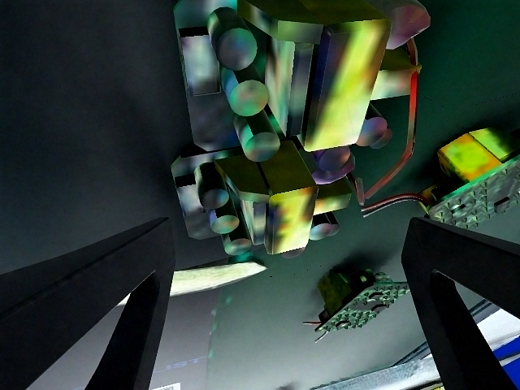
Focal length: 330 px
1. Move the jaws to point at the green circuit board @ (x=365, y=294): how far each way? Use centimetres.
right 4; down 6
2. Move the jaws to point at point (x=494, y=322): how far each way? Use centimetres.
right 28; down 27
3. how far to point (x=275, y=304) from the fingertips
Use centimetres. Number only.
11
4. What advance is still needed to bring the fingertips level with point (x=356, y=217)? Use centimetres. Number only.
5
5. State whether point (x=356, y=217) appears left or right of the gripper.
right
